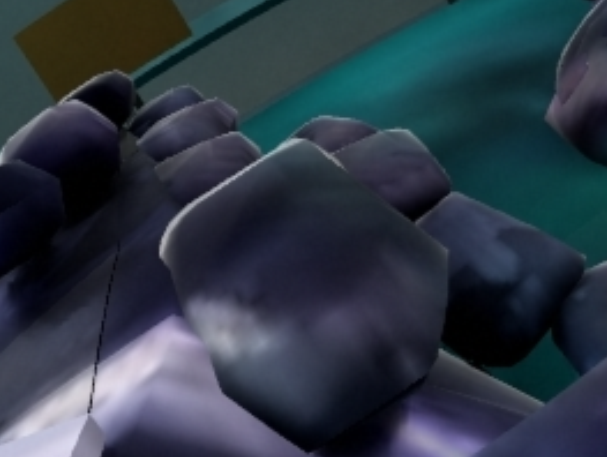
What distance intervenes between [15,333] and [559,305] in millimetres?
151

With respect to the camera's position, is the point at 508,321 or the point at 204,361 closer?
the point at 204,361

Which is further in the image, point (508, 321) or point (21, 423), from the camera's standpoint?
point (508, 321)

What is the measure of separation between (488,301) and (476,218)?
35mm

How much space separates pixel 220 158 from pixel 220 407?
0.396 ft

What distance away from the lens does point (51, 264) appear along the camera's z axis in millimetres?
171

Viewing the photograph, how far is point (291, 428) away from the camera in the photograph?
7.8cm

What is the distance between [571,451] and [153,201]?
139mm

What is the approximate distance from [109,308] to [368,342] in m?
0.058

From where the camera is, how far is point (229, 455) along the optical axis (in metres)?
0.071

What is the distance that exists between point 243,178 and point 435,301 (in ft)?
0.172

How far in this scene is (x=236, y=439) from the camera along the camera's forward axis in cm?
7.4

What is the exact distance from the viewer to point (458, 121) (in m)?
0.421

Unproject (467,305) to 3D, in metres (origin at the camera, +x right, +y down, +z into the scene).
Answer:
(0.048, 0.022, 0.173)

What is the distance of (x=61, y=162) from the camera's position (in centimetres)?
19.2

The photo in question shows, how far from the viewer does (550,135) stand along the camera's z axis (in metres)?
0.344

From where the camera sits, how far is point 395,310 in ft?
0.261

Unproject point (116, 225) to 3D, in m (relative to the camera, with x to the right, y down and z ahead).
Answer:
(-0.054, -0.001, 0.170)

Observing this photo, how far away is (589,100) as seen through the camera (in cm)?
31.2

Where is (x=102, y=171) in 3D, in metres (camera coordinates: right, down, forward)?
(-0.067, -0.019, 0.196)
